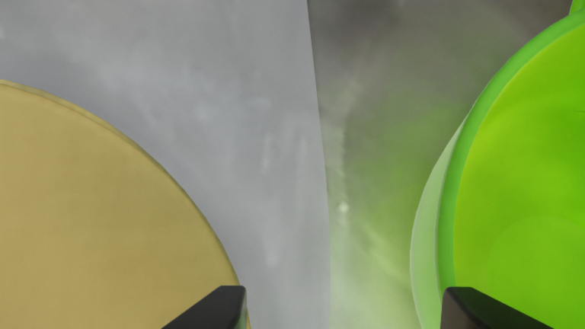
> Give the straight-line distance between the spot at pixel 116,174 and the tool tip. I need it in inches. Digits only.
3.1
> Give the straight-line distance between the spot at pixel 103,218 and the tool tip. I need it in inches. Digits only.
3.0
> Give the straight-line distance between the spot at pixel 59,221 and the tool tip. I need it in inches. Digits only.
3.2
